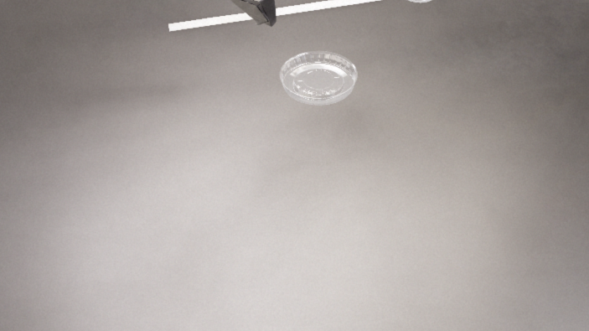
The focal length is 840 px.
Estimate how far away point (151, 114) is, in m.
0.482
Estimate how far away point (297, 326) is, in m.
0.378
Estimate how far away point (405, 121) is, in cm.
49.6
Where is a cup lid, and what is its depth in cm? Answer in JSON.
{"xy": [322, 73], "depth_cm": 51.8}
